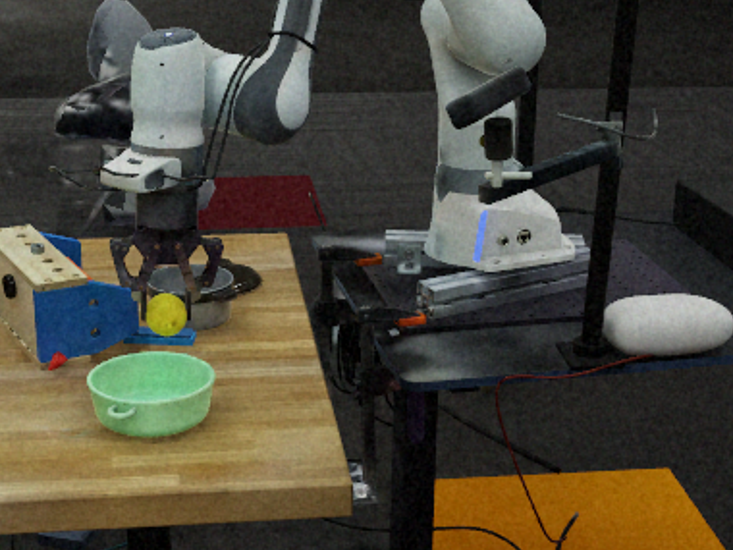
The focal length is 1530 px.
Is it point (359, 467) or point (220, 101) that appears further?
point (359, 467)

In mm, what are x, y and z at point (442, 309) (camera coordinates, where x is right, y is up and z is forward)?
(108, -49, 2162)

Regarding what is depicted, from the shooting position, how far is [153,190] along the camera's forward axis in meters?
1.797

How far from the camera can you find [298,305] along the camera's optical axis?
2.244m

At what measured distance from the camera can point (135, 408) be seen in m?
1.791

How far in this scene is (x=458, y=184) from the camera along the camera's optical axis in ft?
7.200

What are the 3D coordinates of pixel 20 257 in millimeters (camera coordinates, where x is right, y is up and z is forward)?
(-467, 23, 2061)

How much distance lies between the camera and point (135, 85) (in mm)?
1804

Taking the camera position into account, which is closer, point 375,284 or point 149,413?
point 149,413

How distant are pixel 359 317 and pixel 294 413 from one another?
263 millimetres

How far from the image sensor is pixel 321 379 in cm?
199.3

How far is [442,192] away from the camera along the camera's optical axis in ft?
7.271

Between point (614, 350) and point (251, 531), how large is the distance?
1.281 meters

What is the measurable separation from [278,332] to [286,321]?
45 mm

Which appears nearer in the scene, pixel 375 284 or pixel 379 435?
pixel 375 284

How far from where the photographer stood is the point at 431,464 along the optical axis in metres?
2.353

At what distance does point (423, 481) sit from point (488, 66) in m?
0.669
